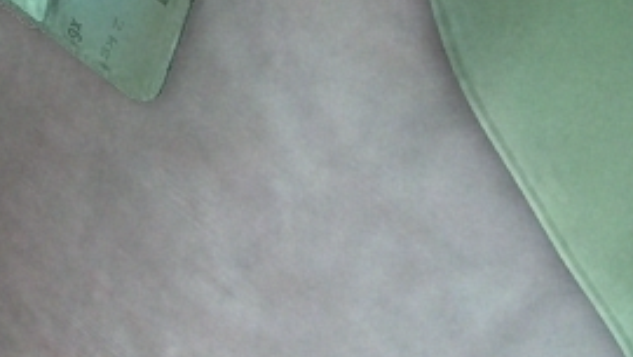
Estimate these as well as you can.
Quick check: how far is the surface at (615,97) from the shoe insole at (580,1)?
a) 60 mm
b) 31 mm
b
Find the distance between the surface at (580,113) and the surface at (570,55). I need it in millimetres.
19 mm.
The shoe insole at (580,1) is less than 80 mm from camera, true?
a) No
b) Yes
a
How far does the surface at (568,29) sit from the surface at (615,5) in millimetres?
14 mm.
